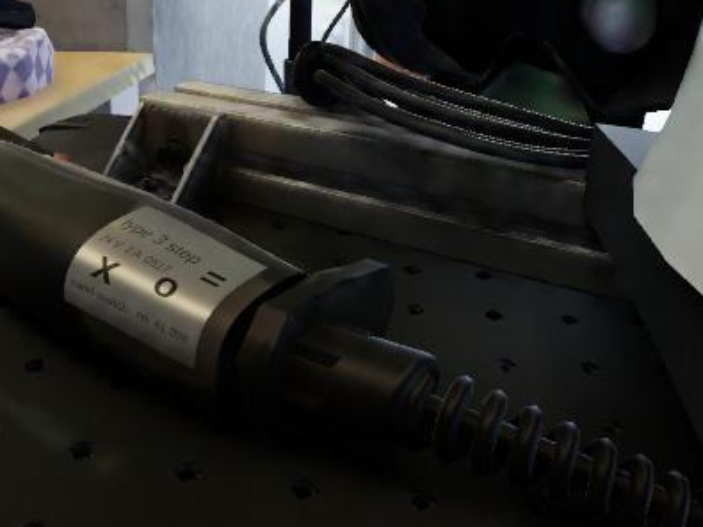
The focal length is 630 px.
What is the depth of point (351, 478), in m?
0.13
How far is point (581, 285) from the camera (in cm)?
19.7
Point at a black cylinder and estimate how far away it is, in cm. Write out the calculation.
Pixel: (248, 328)
Opposite edges: (284, 428), (338, 267)
Span in pixels = √((338 − 284)² + (428 − 267)²) = 170 px
Actual span ≈ 3.8 cm
Depth = focal length × actual span / span in pixels = 630 × 3.8 / 170 = 14.1 cm
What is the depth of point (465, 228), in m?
0.21
